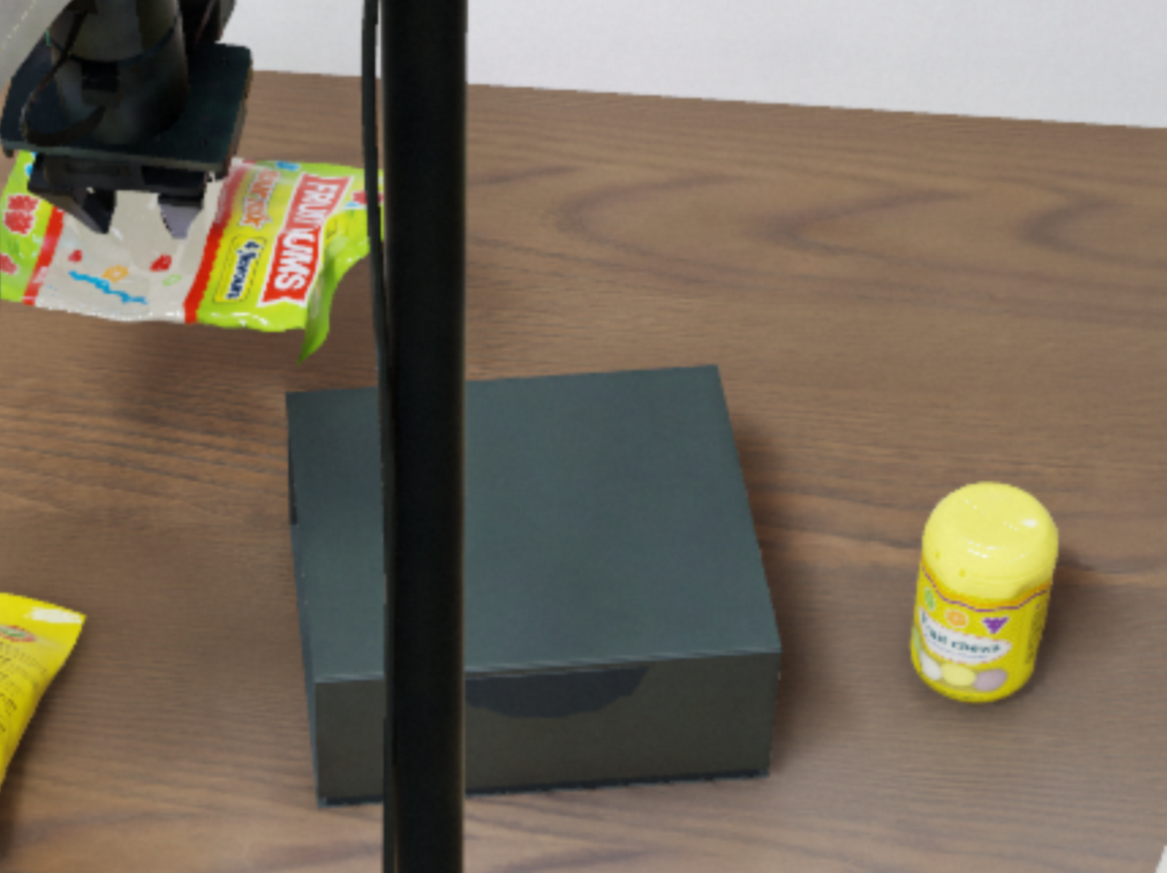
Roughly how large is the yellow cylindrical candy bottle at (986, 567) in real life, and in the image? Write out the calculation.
Real span: about 10.1 cm
Opposite edges: (970, 701), (997, 484)
Span in the image = sqrt((997 - 970)^2 + (701 - 484)^2) = 219 px
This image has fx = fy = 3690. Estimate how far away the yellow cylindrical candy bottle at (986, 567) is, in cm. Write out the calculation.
Depth = focal length * real span / span in the image = 3690 * 10.1 / 219 = 170.2 cm
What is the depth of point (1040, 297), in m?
1.861
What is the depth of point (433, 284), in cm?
104.5
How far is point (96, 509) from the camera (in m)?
1.768
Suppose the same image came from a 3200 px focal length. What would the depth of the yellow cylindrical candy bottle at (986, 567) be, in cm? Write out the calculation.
Depth = focal length * real span / span in the image = 3200 * 10.1 / 219 = 147.6 cm
